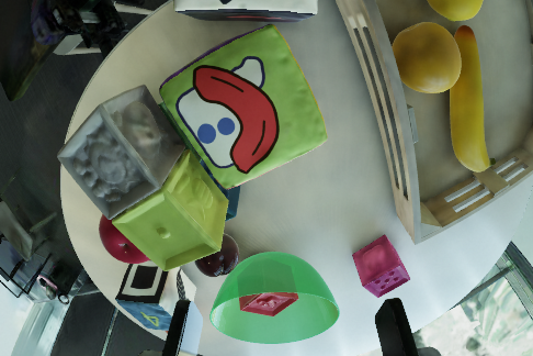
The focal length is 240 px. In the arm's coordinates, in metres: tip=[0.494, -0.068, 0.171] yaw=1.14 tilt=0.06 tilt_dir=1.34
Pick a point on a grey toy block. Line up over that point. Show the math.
Grey toy block: pixel (131, 129)
Spot straight below the gripper: (276, 157)
Offset right in the picture ~ -0.084 m
Offset up in the picture ~ 0.067 m
Picture right, in the arm's axes = (cos(yaw), sin(yaw)) = (cos(1.14), sin(1.14)) = (0.418, 0.909)
Picture up, in the arm's axes = (-sin(yaw), cos(yaw)) = (-0.909, 0.418)
Move = offset right * picture right + offset up * picture up = -0.084 * (0.418, 0.909) + 0.067 * (-0.909, 0.418) = (-0.096, -0.048) m
New position = tip + move = (0.494, -0.068) + (-0.096, -0.048) = (0.398, -0.116) m
Length of the move = sqrt((-0.096)**2 + (-0.048)**2) = 0.107 m
Lined up already (within 0.02 m)? 0.107 >= 0.02, so no
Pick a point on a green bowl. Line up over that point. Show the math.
Green bowl: pixel (269, 278)
Spot straight below the gripper: (276, 157)
Offset right in the picture ~ -0.011 m
Offset up in the picture ~ -0.099 m
Picture right, in the arm's axes = (cos(yaw), sin(yaw)) = (cos(1.14), sin(1.14)) = (0.418, 0.909)
Picture up, in the arm's axes = (-sin(yaw), cos(yaw)) = (-0.909, 0.418)
Move = offset right * picture right + offset up * picture up = -0.011 * (0.418, 0.909) + (-0.099) * (-0.909, 0.418) = (0.085, -0.051) m
New position = tip + move = (0.494, -0.068) + (0.085, -0.051) = (0.579, -0.119) m
Length of the move = sqrt(0.085**2 + (-0.051)**2) = 0.099 m
Lined up already (within 0.02 m)? 0.099 >= 0.02, so no
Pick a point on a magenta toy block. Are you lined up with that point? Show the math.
Magenta toy block: pixel (381, 254)
Spot straight below the gripper: (276, 157)
Offset right in the picture ~ 0.132 m
Offset up in the picture ~ -0.126 m
Picture right, in the arm's axes = (cos(yaw), sin(yaw)) = (cos(1.14), sin(1.14)) = (0.418, 0.909)
Picture up, in the arm's axes = (-sin(yaw), cos(yaw)) = (-0.909, 0.418)
Move = offset right * picture right + offset up * picture up = 0.132 * (0.418, 0.909) + (-0.126) * (-0.909, 0.418) = (0.170, 0.067) m
New position = tip + move = (0.494, -0.068) + (0.170, 0.067) = (0.664, -0.001) m
Length of the move = sqrt(0.170**2 + 0.067**2) = 0.183 m
Lined up (within 0.02 m)? 0.183 >= 0.02, so no
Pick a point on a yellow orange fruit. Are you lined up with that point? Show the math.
Yellow orange fruit: pixel (419, 54)
Spot straight below the gripper: (276, 157)
Offset right in the picture ~ 0.101 m
Offset up in the picture ~ 0.108 m
Picture right, in the arm's axes = (cos(yaw), sin(yaw)) = (cos(1.14), sin(1.14)) = (0.418, 0.909)
Picture up, in the arm's axes = (-sin(yaw), cos(yaw)) = (-0.909, 0.418)
Move = offset right * picture right + offset up * picture up = 0.101 * (0.418, 0.909) + 0.108 * (-0.909, 0.418) = (-0.056, 0.137) m
New position = tip + move = (0.494, -0.068) + (-0.056, 0.137) = (0.438, 0.069) m
Length of the move = sqrt((-0.056)**2 + 0.137**2) = 0.148 m
Lined up (within 0.02 m)? 0.148 >= 0.02, so no
